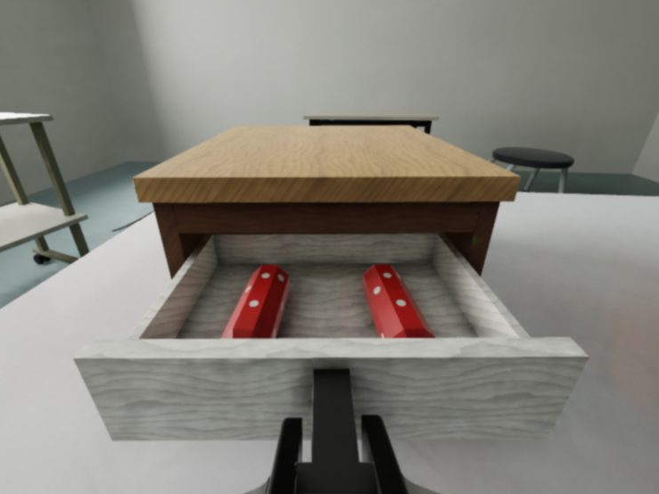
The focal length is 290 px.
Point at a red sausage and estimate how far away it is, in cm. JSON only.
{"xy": [401, 313], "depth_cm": 13.3}
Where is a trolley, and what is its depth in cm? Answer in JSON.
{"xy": [9, 221], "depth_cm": 125.8}
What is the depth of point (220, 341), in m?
0.098
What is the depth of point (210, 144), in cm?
22.7
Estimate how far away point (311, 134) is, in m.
0.274
